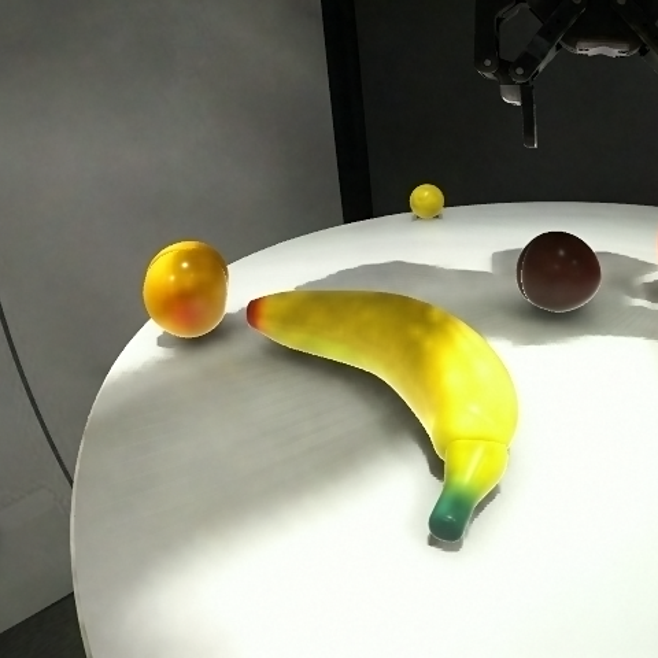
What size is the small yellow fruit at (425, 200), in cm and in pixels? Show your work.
True span ≈ 5.1 cm
Edge pixels: (410, 200), (443, 200)
Apparent span = 443 − 410 = 33 px
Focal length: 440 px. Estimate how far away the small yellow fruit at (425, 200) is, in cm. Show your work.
Distance = focal length × true span ÷ apparent span = 440 × 5.1 ÷ 33 = 68.0 cm
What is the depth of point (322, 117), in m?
1.169
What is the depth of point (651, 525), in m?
0.095
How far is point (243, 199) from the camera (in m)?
1.026
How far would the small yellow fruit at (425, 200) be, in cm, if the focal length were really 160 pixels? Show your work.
Distance = focal length × true span ÷ apparent span = 160 × 5.1 ÷ 33 = 24.7 cm
